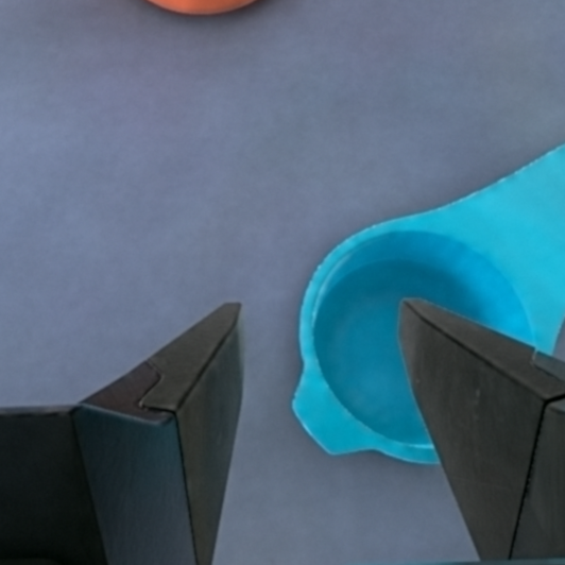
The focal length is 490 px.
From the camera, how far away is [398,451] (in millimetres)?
123

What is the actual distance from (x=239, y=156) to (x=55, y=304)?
87 mm

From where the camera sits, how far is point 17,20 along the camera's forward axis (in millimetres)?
216

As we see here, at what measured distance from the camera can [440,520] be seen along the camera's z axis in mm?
150

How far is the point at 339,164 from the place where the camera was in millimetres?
191

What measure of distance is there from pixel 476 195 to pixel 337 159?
0.061m

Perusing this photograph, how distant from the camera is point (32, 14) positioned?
0.217m

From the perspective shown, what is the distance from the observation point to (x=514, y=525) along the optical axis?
69 millimetres

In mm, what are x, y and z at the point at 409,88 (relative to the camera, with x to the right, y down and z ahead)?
(52, -80, 202)

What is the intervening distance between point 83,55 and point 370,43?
123mm

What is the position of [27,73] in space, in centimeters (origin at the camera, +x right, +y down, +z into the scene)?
(-10.7, -8.8, 20.6)

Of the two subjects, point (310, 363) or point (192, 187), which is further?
point (192, 187)

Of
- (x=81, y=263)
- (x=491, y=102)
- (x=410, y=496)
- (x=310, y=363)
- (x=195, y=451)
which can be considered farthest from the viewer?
(x=491, y=102)

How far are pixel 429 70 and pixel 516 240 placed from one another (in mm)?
98

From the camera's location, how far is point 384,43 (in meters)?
0.210

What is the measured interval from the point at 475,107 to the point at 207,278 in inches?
5.02

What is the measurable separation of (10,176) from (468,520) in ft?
0.628

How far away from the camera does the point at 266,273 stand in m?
0.177

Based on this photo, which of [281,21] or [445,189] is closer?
[445,189]

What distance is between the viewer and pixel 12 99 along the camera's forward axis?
0.664 ft

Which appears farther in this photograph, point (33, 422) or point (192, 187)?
point (192, 187)

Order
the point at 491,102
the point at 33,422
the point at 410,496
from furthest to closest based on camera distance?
the point at 491,102
the point at 410,496
the point at 33,422

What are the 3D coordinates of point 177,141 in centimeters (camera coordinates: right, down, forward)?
(-4.1, -5.6, 19.5)
